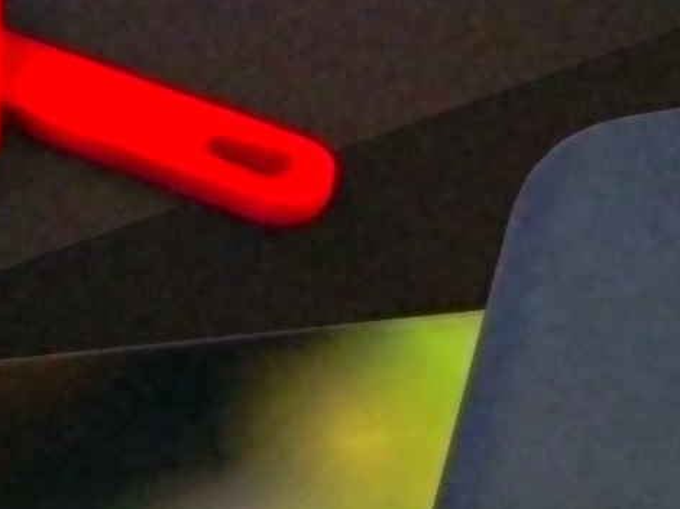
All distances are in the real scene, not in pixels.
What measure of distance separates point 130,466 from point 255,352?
3.4 centimetres

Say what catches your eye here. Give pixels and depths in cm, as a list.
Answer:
- red utensil [129, 142]: 31.3 cm

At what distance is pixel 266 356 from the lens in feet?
0.795

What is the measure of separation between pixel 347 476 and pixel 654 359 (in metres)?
0.067

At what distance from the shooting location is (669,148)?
0.207m

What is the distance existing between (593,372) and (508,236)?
0.035m

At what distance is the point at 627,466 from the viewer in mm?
157

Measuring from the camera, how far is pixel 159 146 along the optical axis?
1.027ft

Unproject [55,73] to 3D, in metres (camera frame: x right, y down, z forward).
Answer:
(-0.065, -0.042, 0.329)

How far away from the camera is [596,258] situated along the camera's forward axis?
0.185m

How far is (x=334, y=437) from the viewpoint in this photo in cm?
22.9

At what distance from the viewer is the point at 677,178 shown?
7.91 inches

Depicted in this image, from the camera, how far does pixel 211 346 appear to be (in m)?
0.243

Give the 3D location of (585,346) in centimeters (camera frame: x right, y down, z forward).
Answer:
(2.9, 1.1, 17.2)
